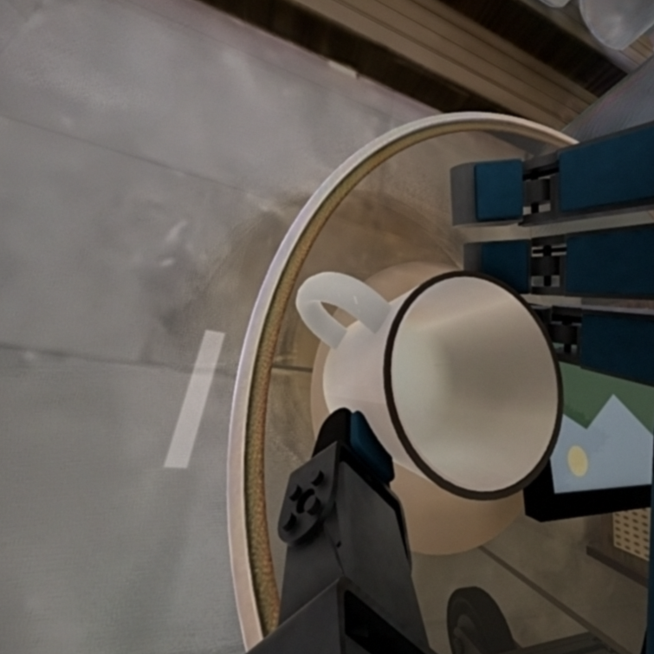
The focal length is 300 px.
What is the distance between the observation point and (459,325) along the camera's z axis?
0.152 meters

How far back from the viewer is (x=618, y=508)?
21.0 centimetres

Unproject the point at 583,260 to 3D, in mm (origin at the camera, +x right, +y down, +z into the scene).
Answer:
(101, -27, 100)

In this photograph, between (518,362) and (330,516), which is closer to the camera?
(330,516)

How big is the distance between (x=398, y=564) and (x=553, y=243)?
0.420 feet

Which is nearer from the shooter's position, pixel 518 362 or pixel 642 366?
pixel 642 366

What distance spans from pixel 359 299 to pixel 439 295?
1.91 inches

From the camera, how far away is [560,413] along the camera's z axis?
107 mm

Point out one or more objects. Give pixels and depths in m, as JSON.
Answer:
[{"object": "white mug", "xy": [446, 393], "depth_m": 0.177}]

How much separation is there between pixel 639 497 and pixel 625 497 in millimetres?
16

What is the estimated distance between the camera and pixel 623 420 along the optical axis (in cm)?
22.9

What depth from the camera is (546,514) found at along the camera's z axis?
0.644ft

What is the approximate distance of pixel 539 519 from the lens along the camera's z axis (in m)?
0.196

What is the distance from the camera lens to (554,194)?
101mm

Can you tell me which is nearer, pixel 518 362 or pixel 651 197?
pixel 651 197

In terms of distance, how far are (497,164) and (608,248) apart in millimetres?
51

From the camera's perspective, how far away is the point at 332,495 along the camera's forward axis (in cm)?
8.1

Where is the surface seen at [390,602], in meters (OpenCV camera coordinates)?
(0.015, 0.056, 0.068)
